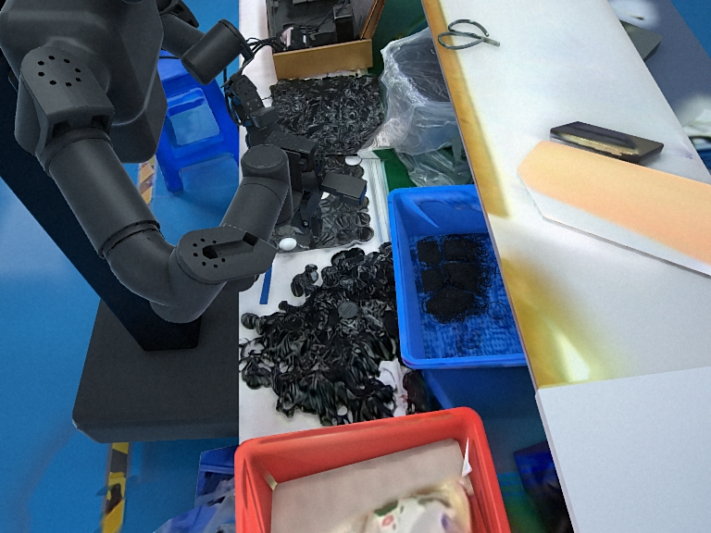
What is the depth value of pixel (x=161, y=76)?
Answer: 2.08 meters.
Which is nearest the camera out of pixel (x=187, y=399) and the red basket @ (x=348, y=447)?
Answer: The red basket @ (x=348, y=447).
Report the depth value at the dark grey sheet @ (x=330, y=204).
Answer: 1.36 meters.
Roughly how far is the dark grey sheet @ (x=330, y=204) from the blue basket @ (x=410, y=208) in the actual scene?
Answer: 0.20 meters.
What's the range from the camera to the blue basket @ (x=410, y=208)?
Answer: 1.25 meters.
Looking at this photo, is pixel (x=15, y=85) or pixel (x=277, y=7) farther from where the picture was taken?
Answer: Pixel (x=277, y=7).
